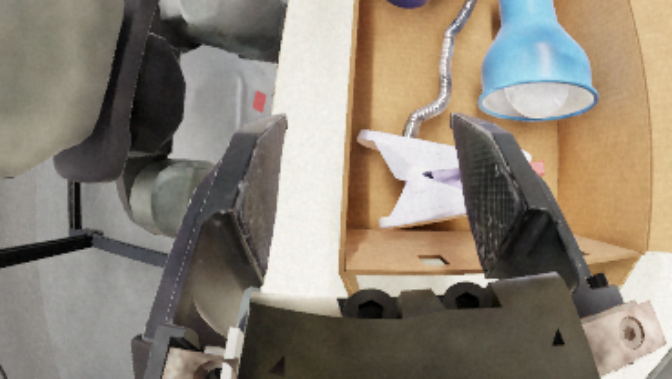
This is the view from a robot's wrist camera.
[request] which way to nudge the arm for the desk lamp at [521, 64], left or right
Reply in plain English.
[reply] For alignment with the desk lamp at [521, 64], the direction of travel is right.
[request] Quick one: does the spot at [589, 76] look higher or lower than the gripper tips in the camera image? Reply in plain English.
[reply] The spot at [589, 76] is higher in the camera image.
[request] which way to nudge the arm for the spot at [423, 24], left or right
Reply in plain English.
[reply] For alignment with the spot at [423, 24], the direction of travel is right.
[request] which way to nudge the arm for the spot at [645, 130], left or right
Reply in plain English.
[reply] For alignment with the spot at [645, 130], the direction of travel is right.
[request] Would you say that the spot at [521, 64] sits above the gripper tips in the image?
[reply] Yes.
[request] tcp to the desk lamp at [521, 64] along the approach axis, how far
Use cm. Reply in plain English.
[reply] To be level with the desk lamp at [521, 64], the gripper must still advance 7.5 centimetres.
